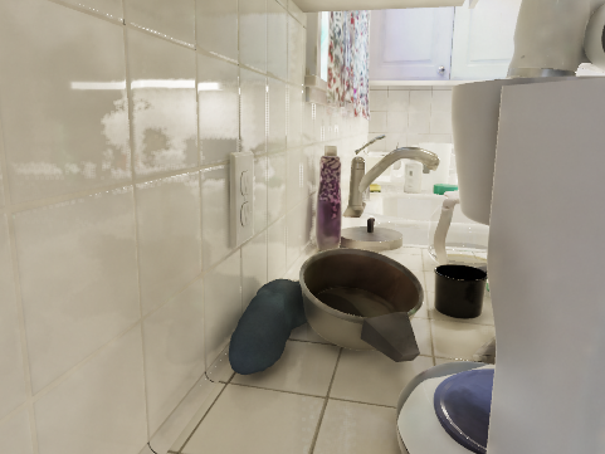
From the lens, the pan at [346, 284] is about 68.3 centimetres away.
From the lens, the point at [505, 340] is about 26.1 centimetres away.
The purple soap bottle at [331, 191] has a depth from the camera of 97.1 centimetres.
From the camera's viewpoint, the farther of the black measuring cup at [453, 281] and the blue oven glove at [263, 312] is the black measuring cup.
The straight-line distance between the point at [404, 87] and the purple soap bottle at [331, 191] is 155.9 centimetres.
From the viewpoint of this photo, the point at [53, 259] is 26.5 centimetres away.
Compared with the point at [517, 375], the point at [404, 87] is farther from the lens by 205.0 centimetres.
